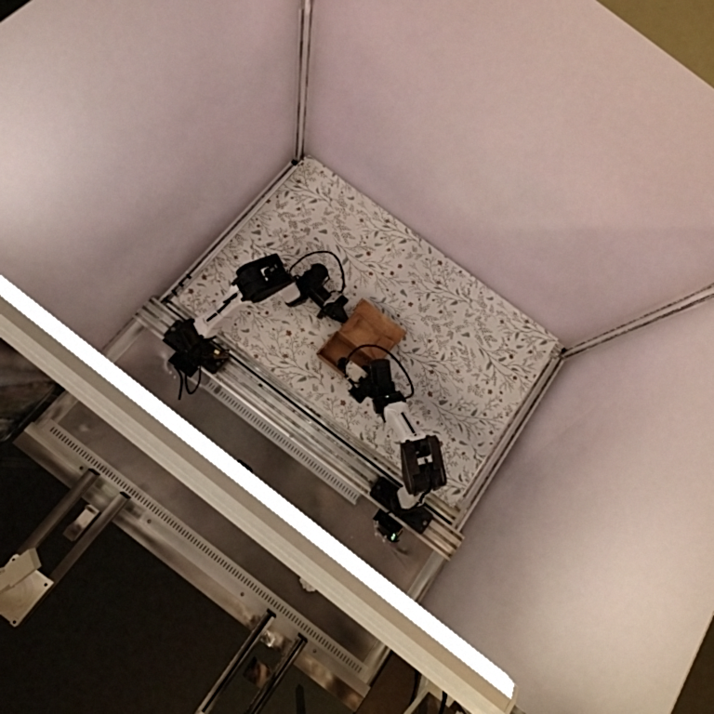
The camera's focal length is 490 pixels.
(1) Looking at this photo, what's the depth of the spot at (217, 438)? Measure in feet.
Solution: 4.9 feet.
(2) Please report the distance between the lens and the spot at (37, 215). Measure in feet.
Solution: 3.2 feet.
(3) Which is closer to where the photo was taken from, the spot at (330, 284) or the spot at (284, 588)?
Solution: The spot at (284, 588).
